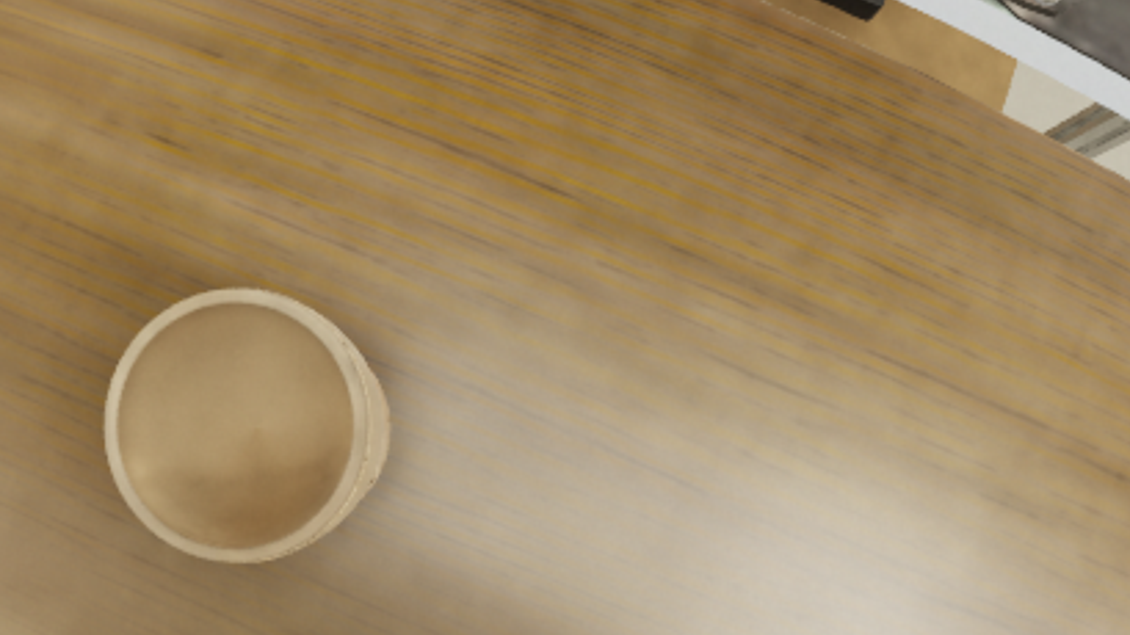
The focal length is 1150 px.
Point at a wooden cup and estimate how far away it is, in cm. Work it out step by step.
Pixel: (227, 462)
Edge pixels: (143, 328), (339, 524)
Size in pixels = sqrt((339 - 143)^2 + (524 - 328)^2) = 277 px
Actual size ≈ 4.8 cm
Depth = focal length * actual size / size in pixels = 1150 * 4.8 / 277 = 19.9 cm
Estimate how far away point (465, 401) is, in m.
0.246
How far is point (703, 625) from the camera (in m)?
0.246
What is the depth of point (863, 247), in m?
0.246
